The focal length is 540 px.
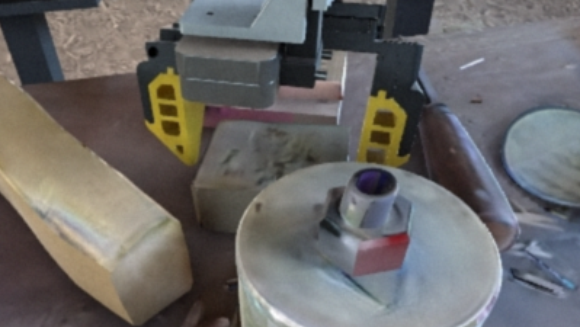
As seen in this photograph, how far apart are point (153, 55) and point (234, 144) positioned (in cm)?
7.4

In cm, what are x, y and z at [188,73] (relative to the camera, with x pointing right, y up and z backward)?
(-4.2, 3.7, -21.9)

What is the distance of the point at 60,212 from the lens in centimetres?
26.7

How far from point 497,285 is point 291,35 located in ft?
0.40

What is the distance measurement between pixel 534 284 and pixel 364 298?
13.5 centimetres

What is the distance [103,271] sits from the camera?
245 millimetres

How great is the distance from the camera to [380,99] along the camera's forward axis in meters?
0.28

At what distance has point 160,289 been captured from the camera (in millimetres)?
273

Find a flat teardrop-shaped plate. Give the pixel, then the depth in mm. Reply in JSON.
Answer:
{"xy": [537, 159], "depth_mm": 373}

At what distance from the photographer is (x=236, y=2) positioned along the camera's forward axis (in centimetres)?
23.2

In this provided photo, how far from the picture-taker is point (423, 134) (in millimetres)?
373

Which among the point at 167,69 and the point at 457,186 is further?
the point at 457,186

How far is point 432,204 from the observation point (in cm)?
24.6

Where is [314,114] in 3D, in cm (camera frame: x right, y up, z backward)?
(1.6, 3.4, -38.7)

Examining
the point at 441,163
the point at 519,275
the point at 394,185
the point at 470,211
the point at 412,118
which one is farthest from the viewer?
the point at 441,163

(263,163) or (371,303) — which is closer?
(371,303)

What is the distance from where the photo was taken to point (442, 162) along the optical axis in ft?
1.11

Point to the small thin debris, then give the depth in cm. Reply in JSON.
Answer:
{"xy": [560, 272], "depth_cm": 30.4}

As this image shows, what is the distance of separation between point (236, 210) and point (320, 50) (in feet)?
0.38
